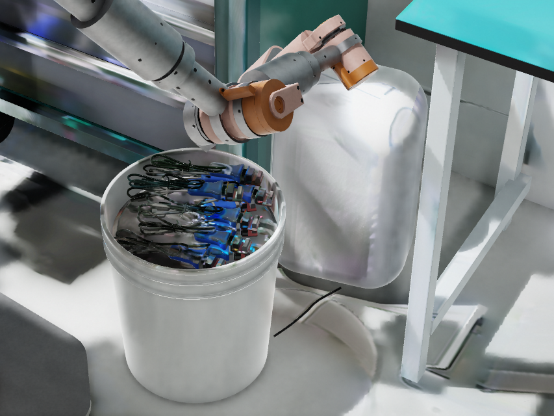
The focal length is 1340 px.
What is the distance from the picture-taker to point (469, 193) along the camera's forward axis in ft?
8.773

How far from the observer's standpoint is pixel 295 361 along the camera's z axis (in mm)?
2333

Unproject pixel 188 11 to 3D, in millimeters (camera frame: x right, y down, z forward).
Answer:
(-144, -320, 2192)

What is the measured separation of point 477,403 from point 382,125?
0.501m

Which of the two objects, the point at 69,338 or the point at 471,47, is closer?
the point at 471,47

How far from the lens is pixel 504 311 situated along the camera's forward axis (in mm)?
2434

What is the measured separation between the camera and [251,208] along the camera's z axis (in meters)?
2.173

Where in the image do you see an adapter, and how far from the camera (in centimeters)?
[230, 170], 217.3 centimeters

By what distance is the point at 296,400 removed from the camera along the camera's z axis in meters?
2.269

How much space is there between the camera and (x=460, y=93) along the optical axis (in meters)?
1.919

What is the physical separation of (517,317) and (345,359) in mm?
330

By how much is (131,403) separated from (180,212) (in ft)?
1.147

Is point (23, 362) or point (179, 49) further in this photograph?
point (23, 362)

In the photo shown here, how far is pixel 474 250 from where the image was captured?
92.92 inches

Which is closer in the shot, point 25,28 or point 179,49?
point 179,49

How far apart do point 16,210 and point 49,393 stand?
490 mm

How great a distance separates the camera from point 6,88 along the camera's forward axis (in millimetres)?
2566

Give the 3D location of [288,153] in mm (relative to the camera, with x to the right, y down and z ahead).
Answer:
(19, -93, 2272)
